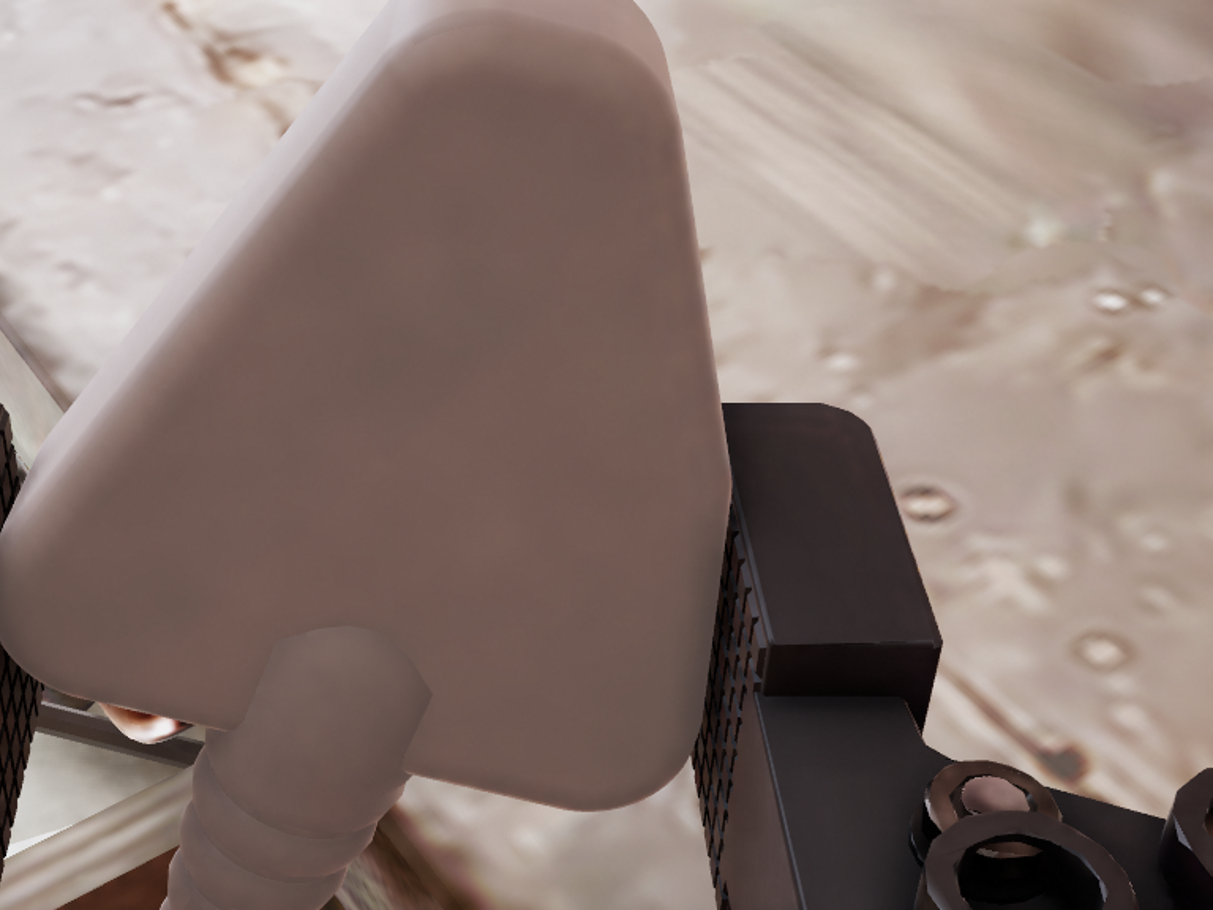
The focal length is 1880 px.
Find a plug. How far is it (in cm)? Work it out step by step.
Location: (365, 413)
Edge pixels: (12, 504), (721, 402)
Size in the image = sqrt((721 - 12)^2 + (504 - 402)^2) = 716 px
Physical size ≈ 3.3 cm
Distance from the camera = focal length * physical size / size in the image = 1880 * 3.3 / 716 = 8.7 cm
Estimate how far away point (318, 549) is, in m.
0.085
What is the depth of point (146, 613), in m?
0.087
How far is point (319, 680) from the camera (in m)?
0.087
